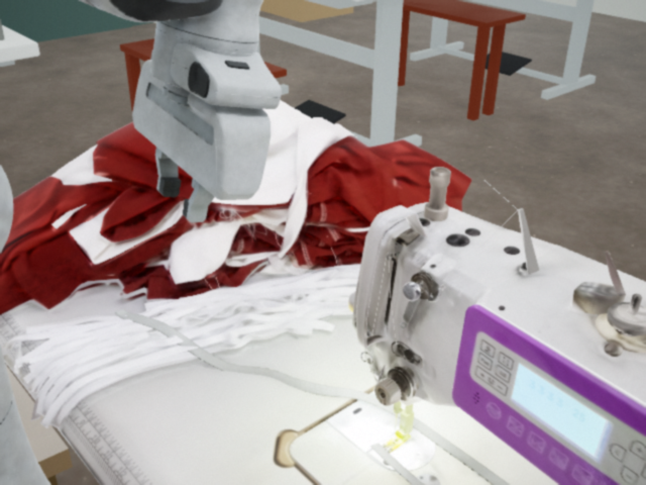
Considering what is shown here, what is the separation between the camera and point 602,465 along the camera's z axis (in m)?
0.417

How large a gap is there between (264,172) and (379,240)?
0.389 meters

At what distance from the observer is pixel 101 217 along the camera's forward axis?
0.843m

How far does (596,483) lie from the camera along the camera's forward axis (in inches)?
16.68

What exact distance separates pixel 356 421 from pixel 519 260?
27.1cm

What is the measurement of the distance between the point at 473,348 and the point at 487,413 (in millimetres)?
47

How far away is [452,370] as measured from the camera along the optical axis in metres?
0.517

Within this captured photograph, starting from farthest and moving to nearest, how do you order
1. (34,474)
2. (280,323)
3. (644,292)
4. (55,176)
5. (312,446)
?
(55,176)
(280,323)
(312,446)
(34,474)
(644,292)

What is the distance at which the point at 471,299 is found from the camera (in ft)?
1.594

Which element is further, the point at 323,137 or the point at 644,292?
the point at 323,137

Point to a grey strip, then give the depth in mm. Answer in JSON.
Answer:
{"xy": [367, 397], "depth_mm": 718}

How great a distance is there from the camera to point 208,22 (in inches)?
22.55

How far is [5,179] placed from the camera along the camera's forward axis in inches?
14.37

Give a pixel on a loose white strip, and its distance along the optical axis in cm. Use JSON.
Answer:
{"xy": [60, 353], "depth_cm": 75.1}

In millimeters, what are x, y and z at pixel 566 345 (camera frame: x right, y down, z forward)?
(148, 62, 431)

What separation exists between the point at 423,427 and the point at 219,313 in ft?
0.890

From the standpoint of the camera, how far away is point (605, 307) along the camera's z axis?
444 mm

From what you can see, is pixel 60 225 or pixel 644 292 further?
pixel 60 225

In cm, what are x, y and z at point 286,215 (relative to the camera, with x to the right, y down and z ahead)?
(-4.6, -3.4, 89.1)
